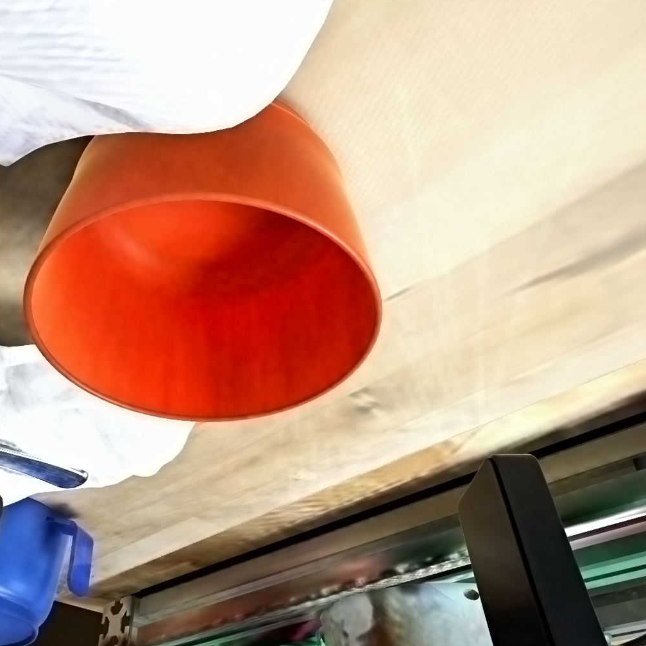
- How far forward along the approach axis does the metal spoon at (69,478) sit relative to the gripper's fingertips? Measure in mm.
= 62
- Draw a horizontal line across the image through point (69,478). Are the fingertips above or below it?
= Above.
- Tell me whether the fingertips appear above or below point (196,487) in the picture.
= Above.
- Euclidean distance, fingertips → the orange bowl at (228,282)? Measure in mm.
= 64
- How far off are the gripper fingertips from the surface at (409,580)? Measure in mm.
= 351
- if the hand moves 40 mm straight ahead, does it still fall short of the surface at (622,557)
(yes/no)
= Yes.
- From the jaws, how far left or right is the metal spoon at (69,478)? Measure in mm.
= left: 74
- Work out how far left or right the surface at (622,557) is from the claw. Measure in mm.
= right: 236
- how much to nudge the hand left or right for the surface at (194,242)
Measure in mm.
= left: 11
